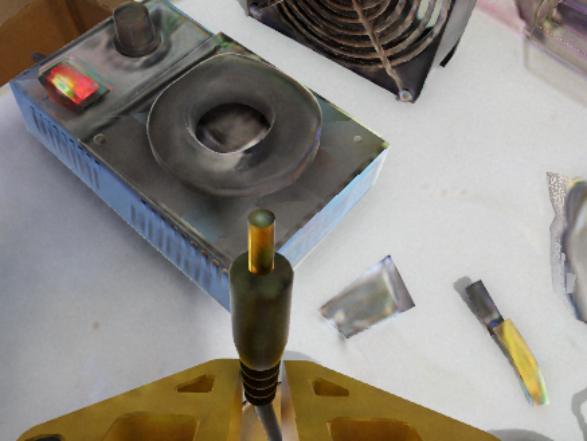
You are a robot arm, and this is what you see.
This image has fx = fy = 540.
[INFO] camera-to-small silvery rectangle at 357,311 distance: 23.7 cm
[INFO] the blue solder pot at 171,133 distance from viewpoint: 21.0 cm
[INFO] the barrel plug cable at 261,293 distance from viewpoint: 6.9 cm
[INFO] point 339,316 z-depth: 23.6 cm
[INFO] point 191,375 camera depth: 8.4 cm
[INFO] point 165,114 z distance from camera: 21.5 cm
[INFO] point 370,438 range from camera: 7.5 cm
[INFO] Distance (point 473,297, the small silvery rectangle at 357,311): 5.0 cm
